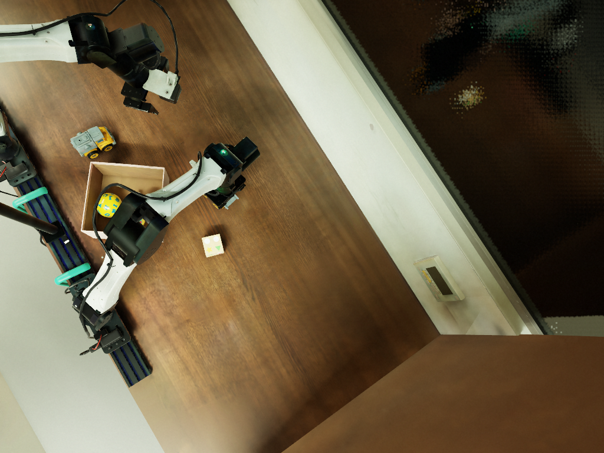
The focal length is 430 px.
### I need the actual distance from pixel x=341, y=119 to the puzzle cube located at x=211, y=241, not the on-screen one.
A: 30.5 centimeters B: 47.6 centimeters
B

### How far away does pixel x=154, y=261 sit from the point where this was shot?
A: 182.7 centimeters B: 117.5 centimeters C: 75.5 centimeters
B

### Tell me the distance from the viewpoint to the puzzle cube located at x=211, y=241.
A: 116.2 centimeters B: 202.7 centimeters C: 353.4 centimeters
A

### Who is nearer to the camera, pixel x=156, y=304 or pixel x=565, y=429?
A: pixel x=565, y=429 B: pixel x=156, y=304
A

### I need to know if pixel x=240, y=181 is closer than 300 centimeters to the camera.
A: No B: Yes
B

